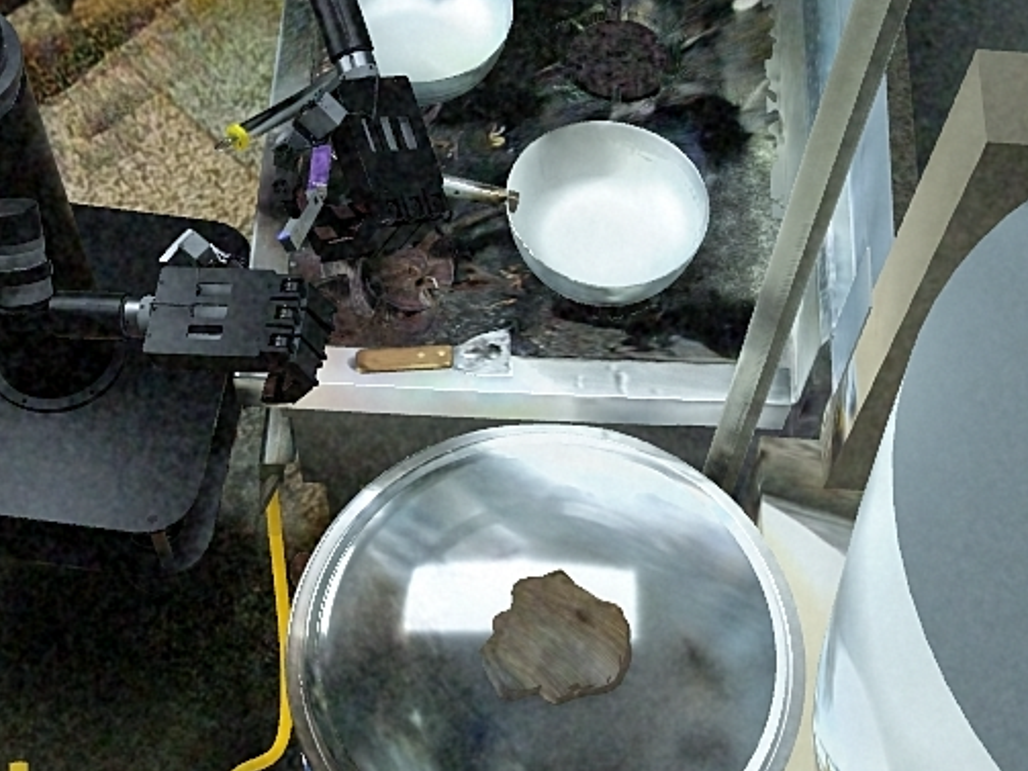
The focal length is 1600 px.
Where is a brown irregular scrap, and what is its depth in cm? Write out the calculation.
Location: (575, 651)
Endpoints: (480, 656), (627, 619)
Apparent size = sqrt((627 - 480)^2 + (656 - 619)^2) = 152 px
Actual size ≈ 16.3 cm
Distance = focal length * actual size / apparent size = 1600 * 16.3 / 152 = 171.6 cm
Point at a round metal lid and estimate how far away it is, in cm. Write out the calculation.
Location: (407, 600)
Endpoints: (321, 734), (770, 585)
Apparent size = sqrt((770 - 321)^2 + (734 - 585)^2) = 473 px
Actual size ≈ 51.7 cm
Distance = focal length * actual size / apparent size = 1600 * 51.7 / 473 = 174.9 cm
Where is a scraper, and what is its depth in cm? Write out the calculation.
Location: (493, 356)
Endpoints: (355, 351), (510, 351)
Apparent size = 510 - 355 = 155 px
Actual size ≈ 18.4 cm
Distance = focal length * actual size / apparent size = 1600 * 18.4 / 155 = 189.9 cm
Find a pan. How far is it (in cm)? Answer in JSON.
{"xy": [626, 219], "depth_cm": 199.9}
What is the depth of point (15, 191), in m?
1.879
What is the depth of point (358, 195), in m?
1.738
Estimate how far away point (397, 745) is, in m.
1.664
